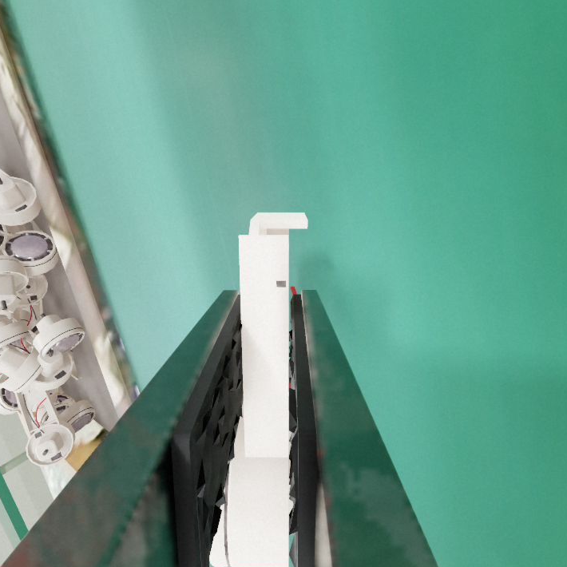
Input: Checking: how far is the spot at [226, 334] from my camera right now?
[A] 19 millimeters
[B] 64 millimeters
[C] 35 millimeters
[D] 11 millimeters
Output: B
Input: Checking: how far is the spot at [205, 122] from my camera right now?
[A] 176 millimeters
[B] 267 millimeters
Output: A
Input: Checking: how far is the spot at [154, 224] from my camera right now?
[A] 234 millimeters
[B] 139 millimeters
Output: A
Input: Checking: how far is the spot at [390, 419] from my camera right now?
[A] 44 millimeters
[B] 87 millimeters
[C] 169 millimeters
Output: C
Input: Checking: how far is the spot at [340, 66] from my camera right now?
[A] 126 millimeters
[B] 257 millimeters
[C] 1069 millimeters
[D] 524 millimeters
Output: A
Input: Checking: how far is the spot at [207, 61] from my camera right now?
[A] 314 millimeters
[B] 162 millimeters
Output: B
